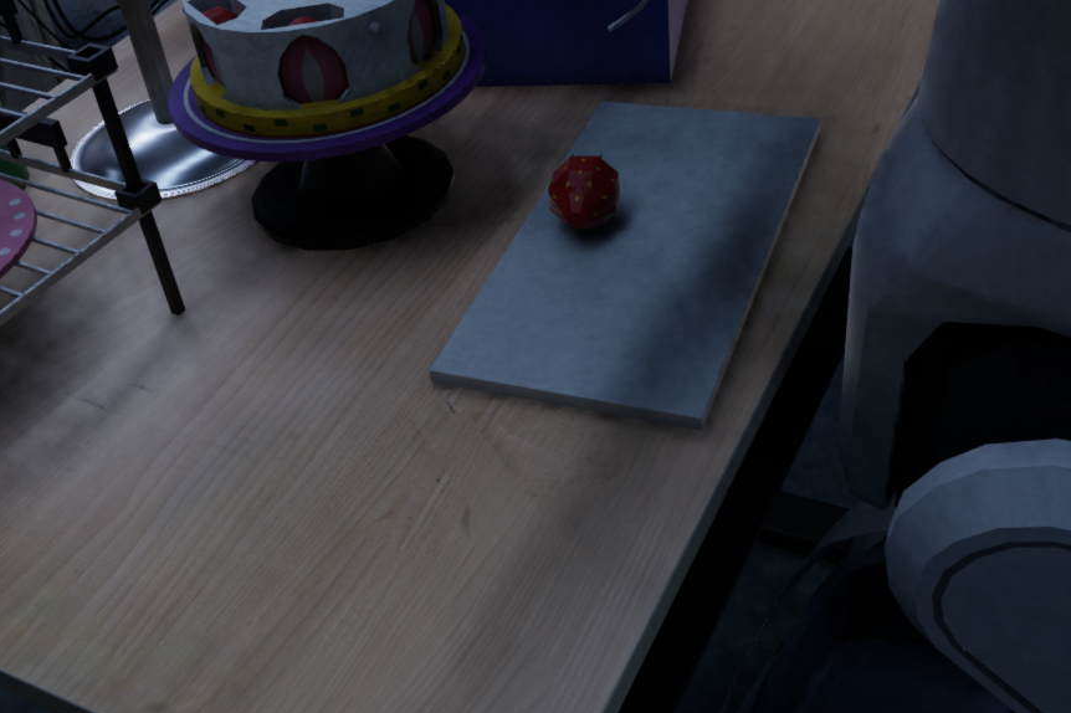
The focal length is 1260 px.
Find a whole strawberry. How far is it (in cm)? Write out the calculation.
Position in the image: (589, 186)
Edges: (549, 191), (619, 191)
Size in the image = 619 - 549 = 70 px
Actual size: about 3.9 cm
Depth = focal length * actual size / size in the image = 1260 * 3.9 / 70 = 70.2 cm
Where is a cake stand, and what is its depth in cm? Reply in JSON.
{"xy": [410, 185], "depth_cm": 75.3}
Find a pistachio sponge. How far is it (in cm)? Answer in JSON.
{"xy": [316, 119], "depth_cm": 65.4}
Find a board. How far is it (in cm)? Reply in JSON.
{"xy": [665, 292], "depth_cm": 64.0}
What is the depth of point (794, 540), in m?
1.269
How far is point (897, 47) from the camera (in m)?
0.813
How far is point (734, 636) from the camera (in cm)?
121.5
